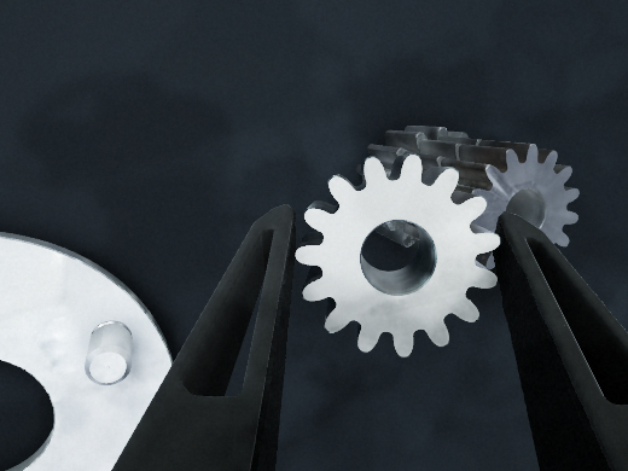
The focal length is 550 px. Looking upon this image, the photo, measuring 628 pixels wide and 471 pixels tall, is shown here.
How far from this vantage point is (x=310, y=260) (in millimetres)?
111

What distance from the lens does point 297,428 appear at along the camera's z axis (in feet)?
0.821

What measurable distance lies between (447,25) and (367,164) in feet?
0.501

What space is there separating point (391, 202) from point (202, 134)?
0.123 meters

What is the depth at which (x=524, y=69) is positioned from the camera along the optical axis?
0.247 m

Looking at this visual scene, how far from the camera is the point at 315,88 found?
0.221 meters

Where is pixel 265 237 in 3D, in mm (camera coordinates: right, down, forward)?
(-9, 0, 113)

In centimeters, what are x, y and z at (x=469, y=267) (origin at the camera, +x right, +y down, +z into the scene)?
(3.2, 0.6, 10.9)

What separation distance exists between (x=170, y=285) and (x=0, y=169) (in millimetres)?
70

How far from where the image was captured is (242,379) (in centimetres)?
23.8

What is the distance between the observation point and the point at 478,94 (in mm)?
243

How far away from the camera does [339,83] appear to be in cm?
22.4

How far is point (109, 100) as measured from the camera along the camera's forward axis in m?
0.201

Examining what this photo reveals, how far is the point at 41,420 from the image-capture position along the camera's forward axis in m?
0.217

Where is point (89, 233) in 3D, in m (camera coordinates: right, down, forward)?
(-0.080, -0.001, 0.209)
